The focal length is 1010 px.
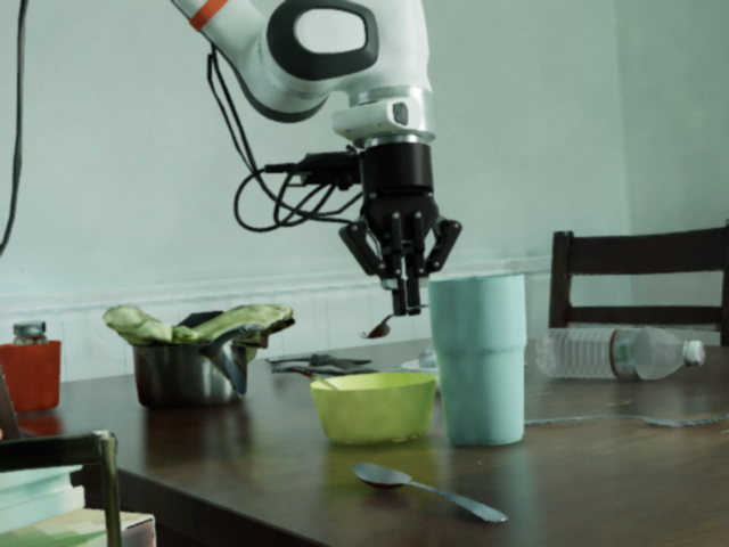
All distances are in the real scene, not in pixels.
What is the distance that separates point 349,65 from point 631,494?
1.723ft

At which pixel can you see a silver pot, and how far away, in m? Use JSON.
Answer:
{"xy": [193, 367], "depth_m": 1.193}

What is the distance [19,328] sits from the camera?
1.243 metres

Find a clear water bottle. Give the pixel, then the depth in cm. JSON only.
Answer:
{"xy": [584, 359], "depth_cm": 121.9}

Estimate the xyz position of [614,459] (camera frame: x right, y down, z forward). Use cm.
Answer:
(19.0, 14.2, 76.8)

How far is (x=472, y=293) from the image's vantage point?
83.9 centimetres

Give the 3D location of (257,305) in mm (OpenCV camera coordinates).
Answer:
(-134, 41, 1266)

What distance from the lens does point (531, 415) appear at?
0.999 m

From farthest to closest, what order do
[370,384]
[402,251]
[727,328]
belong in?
[727,328] → [402,251] → [370,384]

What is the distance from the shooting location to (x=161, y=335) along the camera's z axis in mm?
1184

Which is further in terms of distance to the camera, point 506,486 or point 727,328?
point 727,328

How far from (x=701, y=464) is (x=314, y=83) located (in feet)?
1.704

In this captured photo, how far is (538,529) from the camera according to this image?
0.591 metres

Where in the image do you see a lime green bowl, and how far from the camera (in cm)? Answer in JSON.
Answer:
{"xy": [407, 399], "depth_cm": 88.8}

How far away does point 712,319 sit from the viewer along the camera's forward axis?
1.803m

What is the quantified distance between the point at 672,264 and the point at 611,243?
0.484 feet

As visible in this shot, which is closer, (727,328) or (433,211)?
(433,211)

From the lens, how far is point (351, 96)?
104.7 cm

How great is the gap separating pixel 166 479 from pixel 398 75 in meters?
0.466

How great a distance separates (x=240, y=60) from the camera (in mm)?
1100
